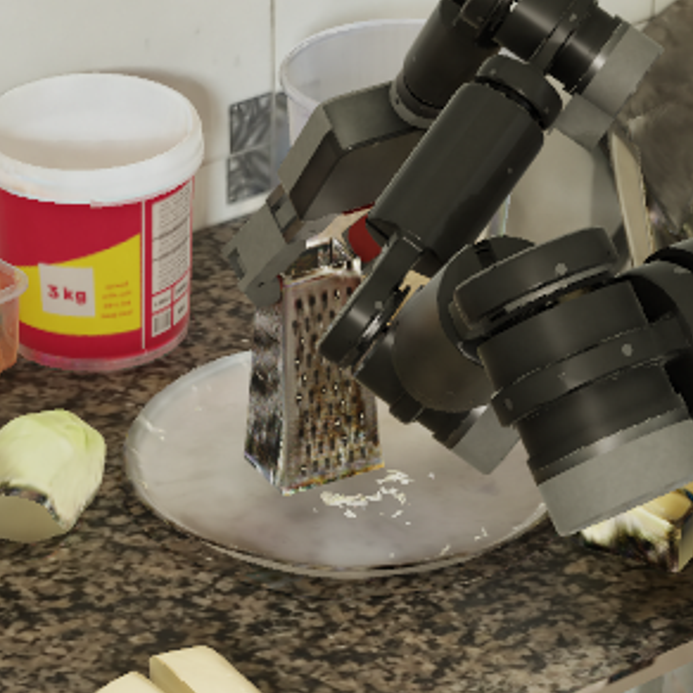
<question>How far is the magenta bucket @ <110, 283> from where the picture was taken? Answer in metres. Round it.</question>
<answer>From the lens, the magenta bucket @ <110, 283> is about 2.8 m away.</answer>
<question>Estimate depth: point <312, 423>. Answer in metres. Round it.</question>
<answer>In this image, the depth of point <312, 423> is roughly 2.7 m.</answer>
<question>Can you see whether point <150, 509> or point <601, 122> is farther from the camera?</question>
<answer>Measured from the camera, the farther of point <150, 509> and point <601, 122> is point <150, 509>.</answer>
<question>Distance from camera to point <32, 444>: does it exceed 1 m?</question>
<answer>yes</answer>
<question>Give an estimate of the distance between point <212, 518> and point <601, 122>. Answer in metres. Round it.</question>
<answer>The Euclidean distance from point <212, 518> to point <601, 122> measures 0.5 m.</answer>
